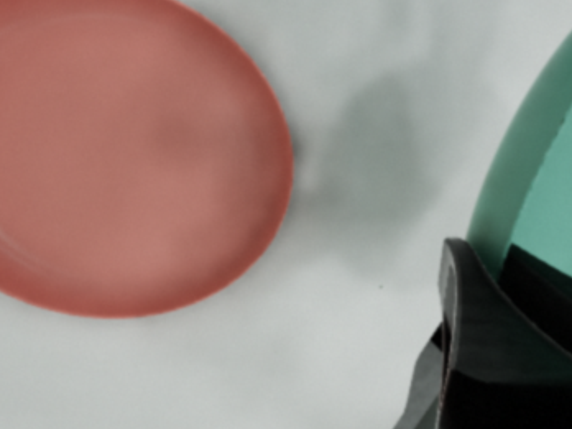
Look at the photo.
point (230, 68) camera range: 22.3 cm
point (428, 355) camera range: 123.3 cm
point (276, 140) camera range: 23.3 cm
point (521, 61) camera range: 24.9 cm
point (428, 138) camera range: 25.7 cm
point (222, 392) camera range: 28.8 cm
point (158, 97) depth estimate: 22.7 cm
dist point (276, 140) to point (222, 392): 21.0 cm
